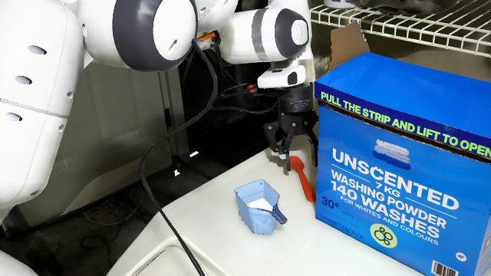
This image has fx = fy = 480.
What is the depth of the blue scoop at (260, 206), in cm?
90.0
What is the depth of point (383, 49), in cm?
131.5
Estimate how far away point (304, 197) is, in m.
0.967
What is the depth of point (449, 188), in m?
0.672
